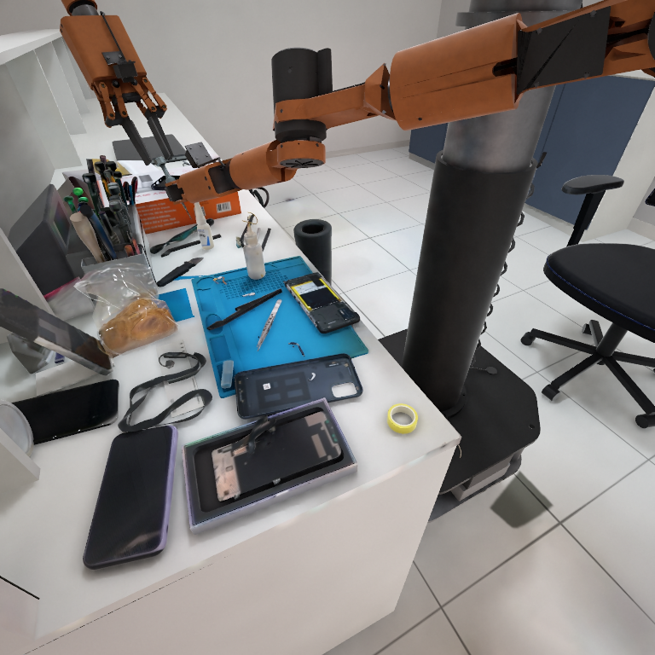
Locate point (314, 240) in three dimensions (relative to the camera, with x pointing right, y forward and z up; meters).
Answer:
(-0.065, 1.820, 0.424)

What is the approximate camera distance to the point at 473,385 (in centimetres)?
99.7

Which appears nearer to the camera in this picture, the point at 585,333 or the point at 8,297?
the point at 8,297

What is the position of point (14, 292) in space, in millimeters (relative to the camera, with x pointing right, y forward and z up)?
(-470, 557, 53)

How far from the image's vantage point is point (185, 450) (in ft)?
1.395

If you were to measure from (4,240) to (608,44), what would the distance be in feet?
2.281

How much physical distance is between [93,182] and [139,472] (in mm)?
558

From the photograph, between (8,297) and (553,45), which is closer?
(553,45)

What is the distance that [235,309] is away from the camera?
641 mm

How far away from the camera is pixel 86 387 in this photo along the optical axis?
513mm

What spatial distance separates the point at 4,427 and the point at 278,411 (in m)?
0.301

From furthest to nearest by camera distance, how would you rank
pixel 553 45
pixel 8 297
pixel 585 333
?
pixel 585 333, pixel 8 297, pixel 553 45

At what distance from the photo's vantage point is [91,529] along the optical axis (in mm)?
364

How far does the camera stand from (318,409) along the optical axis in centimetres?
47.1

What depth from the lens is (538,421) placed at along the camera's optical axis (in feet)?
2.972

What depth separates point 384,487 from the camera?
0.443m

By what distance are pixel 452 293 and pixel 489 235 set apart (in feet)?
0.408
